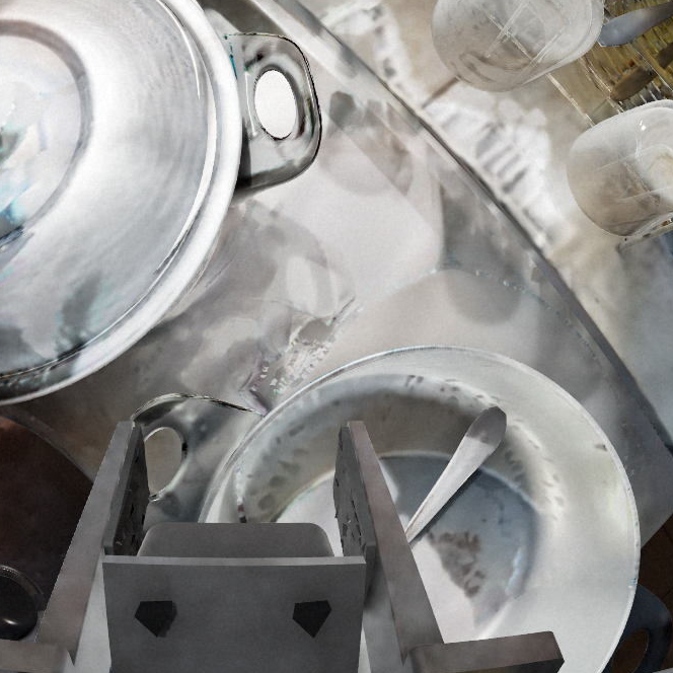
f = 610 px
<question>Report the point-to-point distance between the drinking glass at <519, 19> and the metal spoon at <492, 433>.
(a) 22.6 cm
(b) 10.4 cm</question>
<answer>a</answer>
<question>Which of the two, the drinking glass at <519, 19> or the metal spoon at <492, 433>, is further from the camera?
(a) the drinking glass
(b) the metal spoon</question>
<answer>b</answer>
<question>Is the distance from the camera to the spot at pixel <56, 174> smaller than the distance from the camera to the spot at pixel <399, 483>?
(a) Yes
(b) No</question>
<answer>a</answer>
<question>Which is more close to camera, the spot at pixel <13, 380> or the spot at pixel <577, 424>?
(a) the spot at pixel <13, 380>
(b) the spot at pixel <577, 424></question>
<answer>a</answer>
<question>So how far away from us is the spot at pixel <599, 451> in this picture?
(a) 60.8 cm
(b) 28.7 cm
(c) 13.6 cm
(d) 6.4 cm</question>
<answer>b</answer>
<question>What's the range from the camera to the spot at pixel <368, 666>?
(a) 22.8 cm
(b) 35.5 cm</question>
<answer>b</answer>
